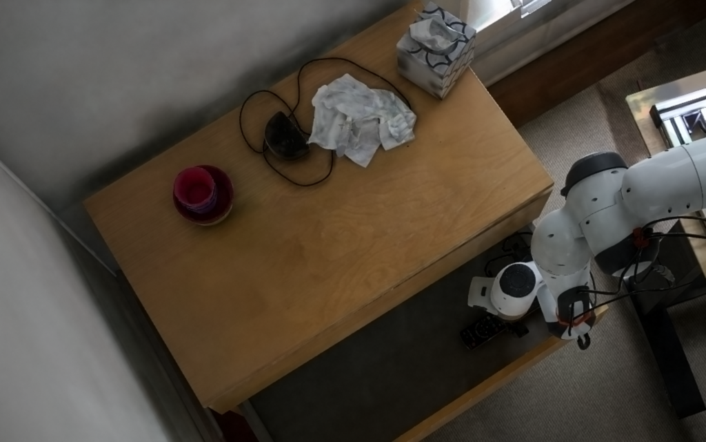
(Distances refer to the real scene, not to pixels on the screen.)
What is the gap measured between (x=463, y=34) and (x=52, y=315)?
922 millimetres

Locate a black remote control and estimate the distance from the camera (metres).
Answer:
(490, 322), 2.481 metres

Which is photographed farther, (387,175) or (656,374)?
(656,374)

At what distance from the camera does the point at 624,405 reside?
273.6 centimetres

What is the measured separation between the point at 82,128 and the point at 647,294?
1.371m

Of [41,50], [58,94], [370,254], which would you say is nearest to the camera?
[41,50]

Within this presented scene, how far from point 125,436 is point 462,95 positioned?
3.196 feet

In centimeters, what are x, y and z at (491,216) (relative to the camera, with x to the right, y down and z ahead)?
(26.9, -0.9, 212.8)

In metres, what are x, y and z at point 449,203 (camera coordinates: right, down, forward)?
(0.188, -0.034, 2.140)

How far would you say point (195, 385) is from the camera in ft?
6.777

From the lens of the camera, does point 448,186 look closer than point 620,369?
Yes

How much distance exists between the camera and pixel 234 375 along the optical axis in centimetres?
206.7

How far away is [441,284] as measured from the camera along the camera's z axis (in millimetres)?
2551

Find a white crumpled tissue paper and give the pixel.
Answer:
[352,141]

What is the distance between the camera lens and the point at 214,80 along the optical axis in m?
2.161

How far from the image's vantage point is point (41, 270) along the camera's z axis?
177.3cm

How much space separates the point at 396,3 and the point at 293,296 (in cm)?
67.1

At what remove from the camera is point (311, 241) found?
213.3 cm

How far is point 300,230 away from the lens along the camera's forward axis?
84.27 inches
